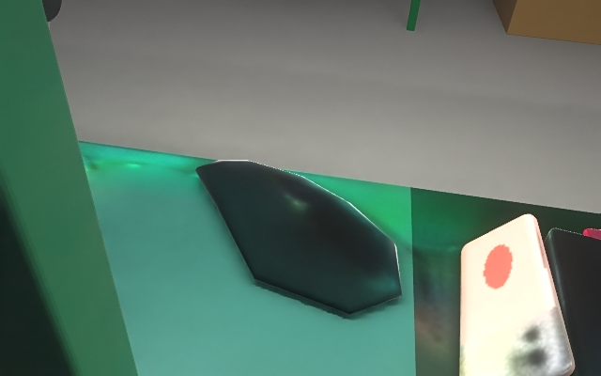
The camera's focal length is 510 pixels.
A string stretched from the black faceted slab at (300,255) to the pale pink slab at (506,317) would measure 187mm.
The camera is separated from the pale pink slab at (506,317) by 426mm.
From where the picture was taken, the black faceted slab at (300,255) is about 488mm away.
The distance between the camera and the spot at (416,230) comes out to 559mm.
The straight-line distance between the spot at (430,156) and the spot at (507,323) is 1628mm.
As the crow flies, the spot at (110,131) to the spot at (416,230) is 1704mm.
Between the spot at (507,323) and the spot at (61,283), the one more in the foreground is the spot at (61,283).
